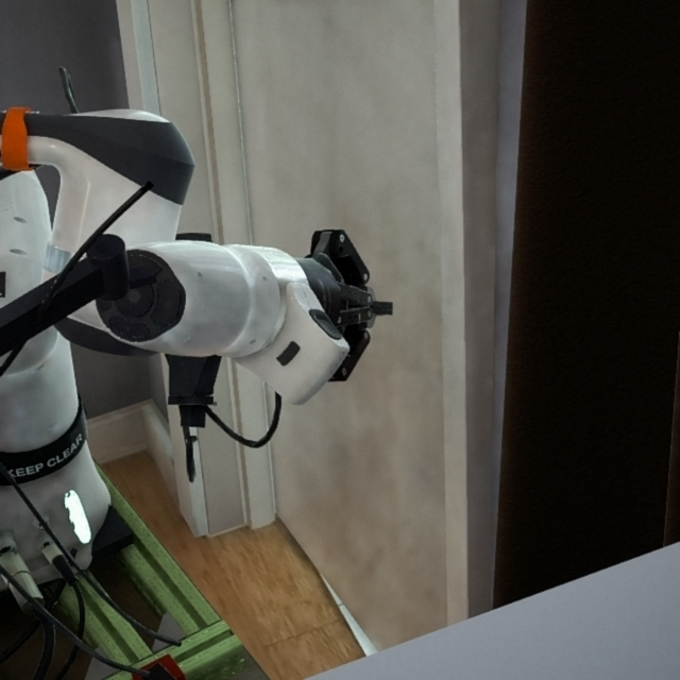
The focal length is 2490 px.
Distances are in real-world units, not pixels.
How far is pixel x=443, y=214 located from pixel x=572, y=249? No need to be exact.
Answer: About 0.6 metres
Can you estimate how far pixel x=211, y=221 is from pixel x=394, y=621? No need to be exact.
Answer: About 0.6 metres
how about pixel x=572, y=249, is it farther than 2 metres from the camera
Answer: Nope
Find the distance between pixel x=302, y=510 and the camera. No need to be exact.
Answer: About 3.4 metres
